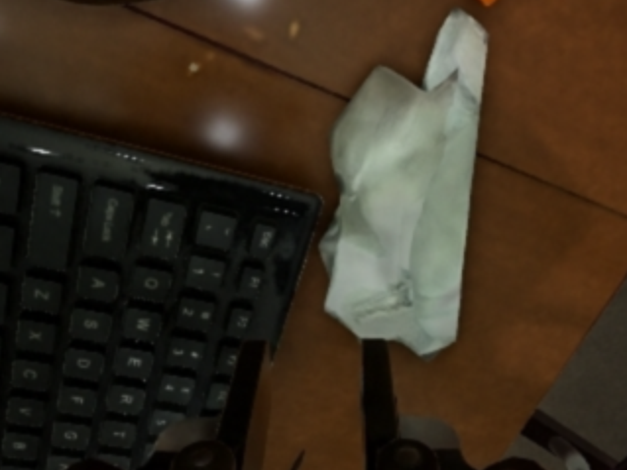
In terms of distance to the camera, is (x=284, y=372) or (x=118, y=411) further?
(x=284, y=372)

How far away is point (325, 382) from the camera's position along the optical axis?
12.02 inches

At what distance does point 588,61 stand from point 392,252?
0.117 meters

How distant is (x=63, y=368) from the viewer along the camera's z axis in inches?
10.09

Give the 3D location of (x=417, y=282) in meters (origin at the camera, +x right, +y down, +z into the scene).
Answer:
(0.048, 0.022, 0.280)

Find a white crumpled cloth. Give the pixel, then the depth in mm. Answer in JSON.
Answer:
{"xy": [388, 181], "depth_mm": 257}

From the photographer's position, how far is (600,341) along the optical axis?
1.351m

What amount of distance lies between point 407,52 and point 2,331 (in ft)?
0.638

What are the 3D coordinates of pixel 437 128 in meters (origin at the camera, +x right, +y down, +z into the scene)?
(0.051, -0.044, 0.252)

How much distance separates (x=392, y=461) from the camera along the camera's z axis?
11.3cm

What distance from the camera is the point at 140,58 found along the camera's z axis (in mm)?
229

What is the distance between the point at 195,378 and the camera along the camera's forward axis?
0.263 metres

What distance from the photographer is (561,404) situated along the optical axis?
141.3cm

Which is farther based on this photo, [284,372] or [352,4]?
[284,372]

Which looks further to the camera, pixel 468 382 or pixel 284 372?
pixel 468 382

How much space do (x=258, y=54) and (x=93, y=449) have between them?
0.610ft

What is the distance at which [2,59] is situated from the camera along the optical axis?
0.223m

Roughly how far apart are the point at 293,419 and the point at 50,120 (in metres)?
0.180
